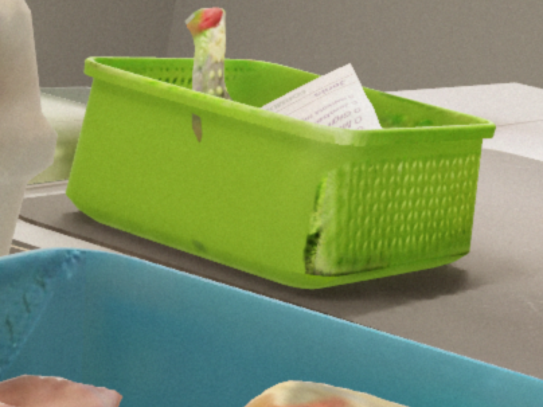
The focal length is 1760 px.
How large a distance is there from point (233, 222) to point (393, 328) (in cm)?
7.8

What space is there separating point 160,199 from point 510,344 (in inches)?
5.95

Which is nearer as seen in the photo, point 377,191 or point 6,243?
point 6,243

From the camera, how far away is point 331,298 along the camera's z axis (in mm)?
681

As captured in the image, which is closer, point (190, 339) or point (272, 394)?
point (272, 394)

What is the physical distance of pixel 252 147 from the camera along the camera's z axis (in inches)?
26.82

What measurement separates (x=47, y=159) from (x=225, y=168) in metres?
0.193

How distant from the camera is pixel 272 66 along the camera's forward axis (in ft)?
2.723

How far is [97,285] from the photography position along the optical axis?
42.7cm

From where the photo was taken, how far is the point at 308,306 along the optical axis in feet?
2.174

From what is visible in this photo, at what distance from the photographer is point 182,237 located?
700mm

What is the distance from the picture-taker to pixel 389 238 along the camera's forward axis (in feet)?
2.314

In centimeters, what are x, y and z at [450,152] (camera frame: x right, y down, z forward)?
(7.5, -2.1, 73.7)

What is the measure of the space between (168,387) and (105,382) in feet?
0.057

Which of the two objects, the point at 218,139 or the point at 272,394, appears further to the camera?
the point at 218,139

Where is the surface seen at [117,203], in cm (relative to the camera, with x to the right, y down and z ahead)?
(-6.2, 0.0, 71.7)

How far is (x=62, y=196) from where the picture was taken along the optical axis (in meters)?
0.777

